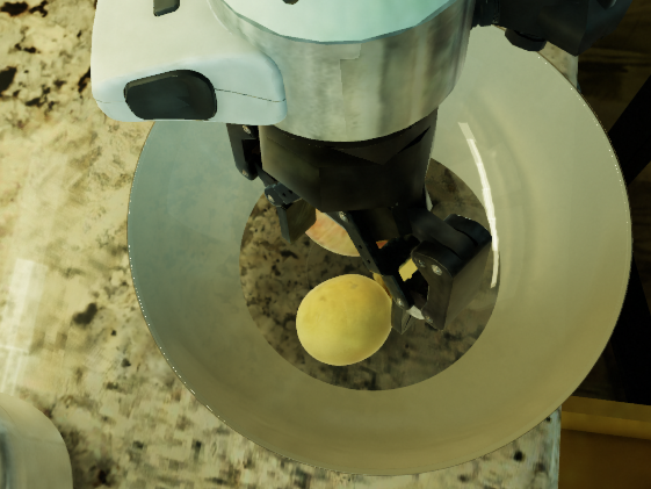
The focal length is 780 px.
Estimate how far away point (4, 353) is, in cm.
53.8
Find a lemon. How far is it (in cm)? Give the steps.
Position in the image: (354, 301)
Edges: (300, 342), (389, 298)
Size in the image = √((389 − 300)² + (342 − 298)²) = 99 px
Physical size ≈ 6.3 cm
Depth = focal length × physical size / size in the image = 780 × 6.3 / 99 = 49.6 cm
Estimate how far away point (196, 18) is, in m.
0.248
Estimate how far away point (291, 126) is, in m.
0.262
